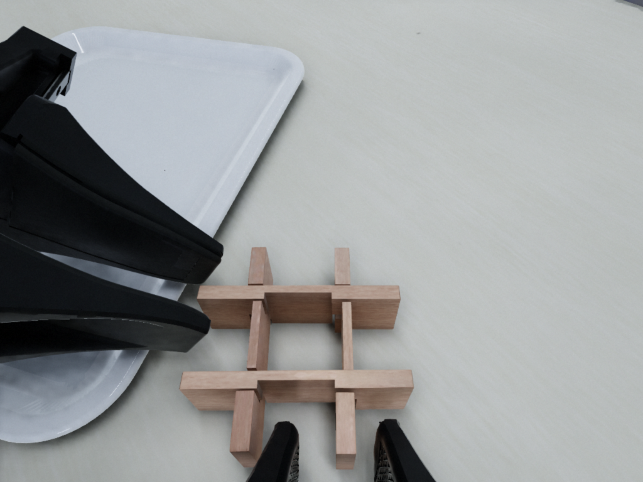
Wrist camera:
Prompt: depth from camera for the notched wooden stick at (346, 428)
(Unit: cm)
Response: around 12.3 centimetres

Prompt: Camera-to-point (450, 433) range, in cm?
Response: around 14.5 centimetres

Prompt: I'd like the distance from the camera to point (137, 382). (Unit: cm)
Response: around 15.9 centimetres

